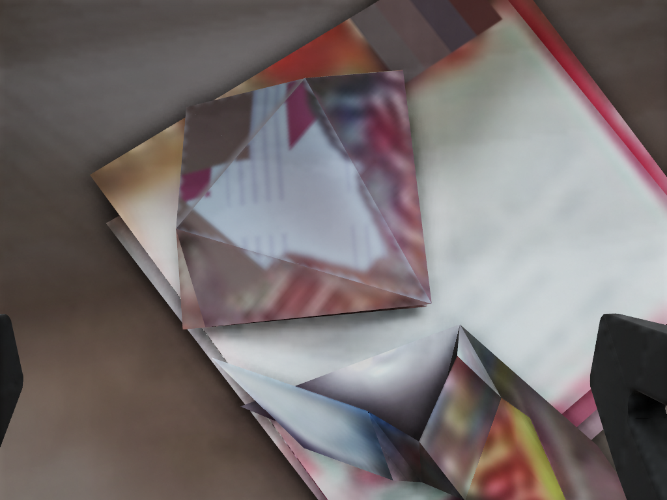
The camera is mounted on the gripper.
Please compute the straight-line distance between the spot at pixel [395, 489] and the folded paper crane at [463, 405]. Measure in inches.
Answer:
Around 1.4in.
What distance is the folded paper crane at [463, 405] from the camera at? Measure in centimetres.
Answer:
Roughly 19.1cm.
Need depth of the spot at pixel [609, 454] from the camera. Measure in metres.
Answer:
It's roughly 0.216m from the lens.
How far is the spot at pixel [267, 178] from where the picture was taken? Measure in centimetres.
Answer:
Around 20.4cm.
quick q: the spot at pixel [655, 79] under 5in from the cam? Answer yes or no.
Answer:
No.
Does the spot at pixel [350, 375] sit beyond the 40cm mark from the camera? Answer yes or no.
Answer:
No.
